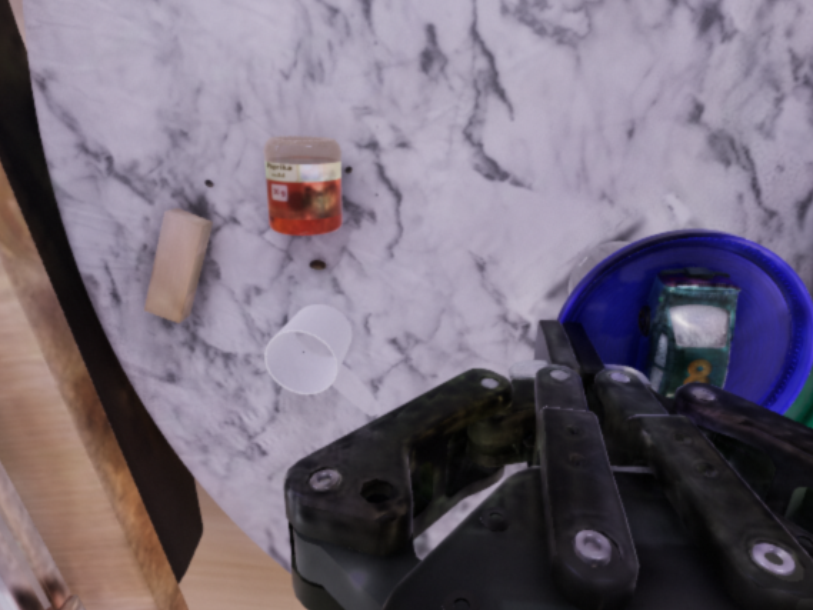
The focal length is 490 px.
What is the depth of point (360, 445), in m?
0.094
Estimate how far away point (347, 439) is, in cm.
9.5
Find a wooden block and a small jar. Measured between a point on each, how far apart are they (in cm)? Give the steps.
Wooden block: at (169, 295), depth ~ 33.2 cm
Small jar: at (293, 170), depth ~ 27.2 cm
Gap in the image plane ~ 12.6 cm
Depth gap = 33.2 - 27.2 = 6.0 cm
Total distance = sqrt(gap in the image plane**2 + depth gap**2) = sqrt(12.6**2 + 6.0**2) = 14.0 cm
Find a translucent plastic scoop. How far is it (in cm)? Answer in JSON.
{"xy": [300, 367], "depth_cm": 34.1}
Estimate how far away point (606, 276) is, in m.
0.161
